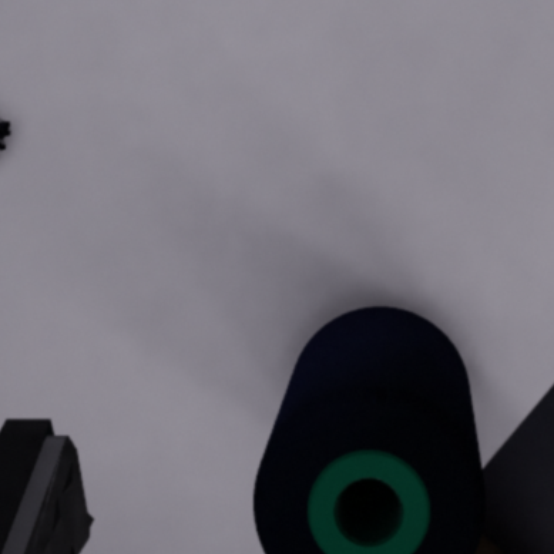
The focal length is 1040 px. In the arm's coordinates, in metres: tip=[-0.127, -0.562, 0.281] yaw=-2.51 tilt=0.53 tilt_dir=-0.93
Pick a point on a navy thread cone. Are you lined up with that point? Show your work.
Navy thread cone: pixel (379, 436)
Where the gripper would land: (434, 234)
Offset right in the image ~ -0.017 m
Offset up in the image ~ -0.036 m
Image right, in the arm's axes = (cos(yaw), sin(yaw)) = (cos(-2.51), sin(-2.51)) = (-0.807, -0.590)
Image up, in the arm's axes = (-sin(yaw), cos(yaw)) = (0.590, -0.807)
Move = offset right * image right + offset up * image up = -0.017 * (-0.807, -0.590) + (-0.036) * (0.590, -0.807) = (-0.008, 0.039) m
Target = tip + move = (-0.127, -0.562) + (-0.008, 0.039) = (-0.135, -0.523) m
Distance to move = sqrt((-0.008)**2 + 0.039**2) = 0.040 m
Lined up (within 0.02 m)? 0.040 >= 0.02, so no
